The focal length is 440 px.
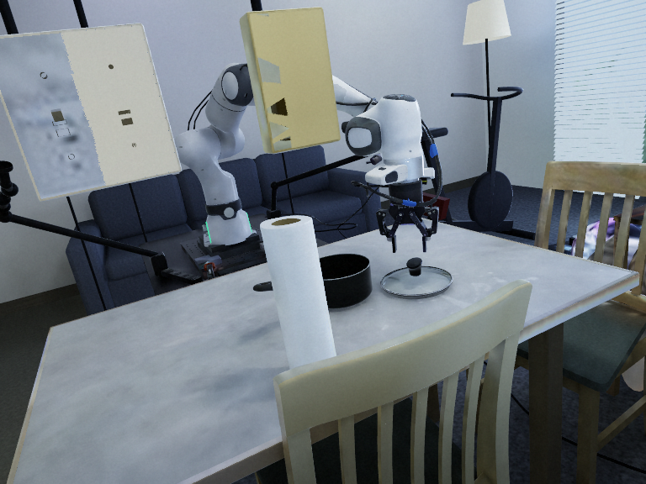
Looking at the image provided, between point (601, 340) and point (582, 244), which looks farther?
point (582, 244)

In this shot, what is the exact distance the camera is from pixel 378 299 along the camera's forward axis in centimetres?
101.4

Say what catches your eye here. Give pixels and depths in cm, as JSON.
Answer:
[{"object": "clear glass lid", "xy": [415, 282], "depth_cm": 101.1}, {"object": "wooden chair", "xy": [368, 382], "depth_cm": 57.0}, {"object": "white paper towel roll", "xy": [297, 246], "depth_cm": 66.2}]

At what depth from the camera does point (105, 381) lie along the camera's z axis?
2.800ft

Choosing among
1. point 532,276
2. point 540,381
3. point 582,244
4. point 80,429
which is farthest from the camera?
point 582,244

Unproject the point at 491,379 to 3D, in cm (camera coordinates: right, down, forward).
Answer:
(29.8, 24.3, 77.4)

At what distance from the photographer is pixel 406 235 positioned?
4.676ft

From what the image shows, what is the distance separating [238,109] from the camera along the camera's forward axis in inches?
50.91

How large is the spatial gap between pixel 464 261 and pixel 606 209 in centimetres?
60.0

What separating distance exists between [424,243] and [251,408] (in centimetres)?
53.3

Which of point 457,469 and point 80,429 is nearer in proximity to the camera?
point 80,429

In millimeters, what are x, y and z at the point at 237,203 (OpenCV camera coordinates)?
(-289, -130, 1484)

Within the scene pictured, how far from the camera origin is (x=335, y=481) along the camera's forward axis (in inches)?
36.99

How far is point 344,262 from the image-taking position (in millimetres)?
1120

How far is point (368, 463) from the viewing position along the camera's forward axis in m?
0.973

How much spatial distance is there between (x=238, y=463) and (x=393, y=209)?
61.8cm

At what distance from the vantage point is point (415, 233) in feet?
4.710

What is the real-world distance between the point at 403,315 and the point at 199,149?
831 millimetres
